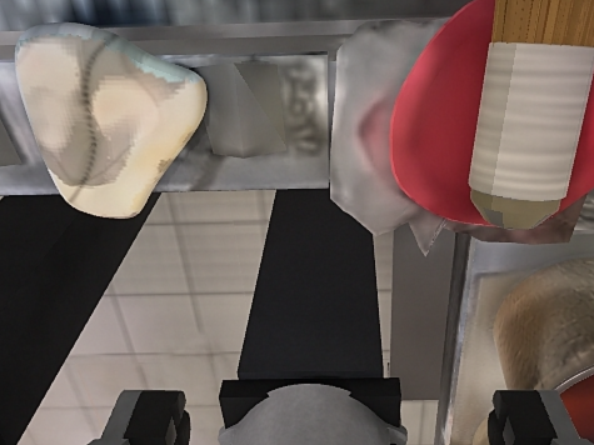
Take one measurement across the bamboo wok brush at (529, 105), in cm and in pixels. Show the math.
Actual span ≈ 4.8 cm
Edges: (481, 98), (583, 113)
Span in the image = √((583 - 481)² + (113 - 98)²) = 103 px
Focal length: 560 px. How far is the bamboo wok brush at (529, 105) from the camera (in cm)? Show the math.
Distance from the camera = focal length · actual span / span in the image = 560 · 4.8 / 103 = 26.1 cm
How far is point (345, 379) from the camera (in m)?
0.536
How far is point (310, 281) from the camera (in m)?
0.651
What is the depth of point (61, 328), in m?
0.755
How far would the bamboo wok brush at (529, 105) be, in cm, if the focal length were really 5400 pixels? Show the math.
Distance from the camera = focal length · actual span / span in the image = 5400 · 4.8 / 103 = 251.7 cm
